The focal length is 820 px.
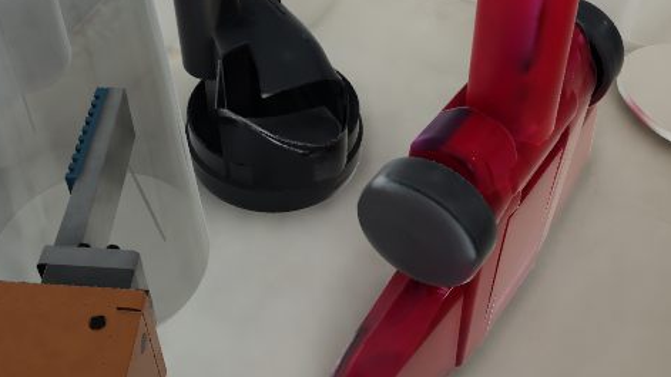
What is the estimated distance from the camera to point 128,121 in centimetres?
27.4

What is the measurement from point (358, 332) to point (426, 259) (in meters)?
0.047

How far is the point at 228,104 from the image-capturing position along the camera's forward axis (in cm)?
43.2

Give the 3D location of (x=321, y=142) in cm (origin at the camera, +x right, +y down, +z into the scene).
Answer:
(-0.8, -2.4, 43.1)

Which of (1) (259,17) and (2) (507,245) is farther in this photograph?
(1) (259,17)

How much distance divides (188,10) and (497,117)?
172 mm

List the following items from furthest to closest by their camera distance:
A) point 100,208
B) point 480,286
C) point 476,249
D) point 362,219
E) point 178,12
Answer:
1. point 178,12
2. point 480,286
3. point 362,219
4. point 476,249
5. point 100,208

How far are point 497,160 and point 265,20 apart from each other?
16.3 centimetres

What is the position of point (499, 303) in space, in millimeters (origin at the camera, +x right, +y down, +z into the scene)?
(79, 55, 397)

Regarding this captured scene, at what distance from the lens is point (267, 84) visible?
0.396m

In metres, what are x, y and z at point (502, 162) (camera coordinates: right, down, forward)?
(0.063, -0.010, 0.311)

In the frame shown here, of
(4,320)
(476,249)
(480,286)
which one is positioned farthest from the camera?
(480,286)

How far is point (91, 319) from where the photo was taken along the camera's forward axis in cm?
19.8

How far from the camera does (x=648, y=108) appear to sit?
0.500 meters

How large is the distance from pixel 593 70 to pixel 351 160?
0.478 ft

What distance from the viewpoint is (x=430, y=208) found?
11.44 inches

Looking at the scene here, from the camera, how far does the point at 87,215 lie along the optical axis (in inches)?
9.12

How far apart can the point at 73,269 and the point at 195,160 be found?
247 mm

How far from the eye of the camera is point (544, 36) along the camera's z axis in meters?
0.289

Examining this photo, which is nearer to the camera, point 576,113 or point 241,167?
point 576,113

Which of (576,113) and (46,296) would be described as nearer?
(46,296)

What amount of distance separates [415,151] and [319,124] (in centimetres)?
13.6

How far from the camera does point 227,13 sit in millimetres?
411
